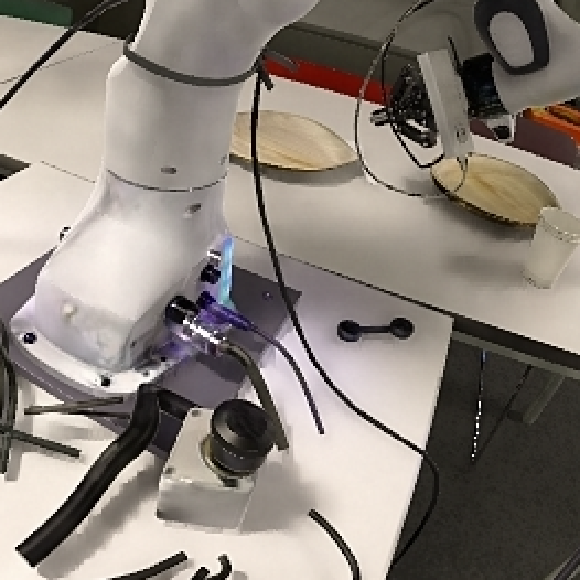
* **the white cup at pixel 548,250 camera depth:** 74 cm.
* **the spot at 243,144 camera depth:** 95 cm.
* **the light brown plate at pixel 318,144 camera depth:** 102 cm.
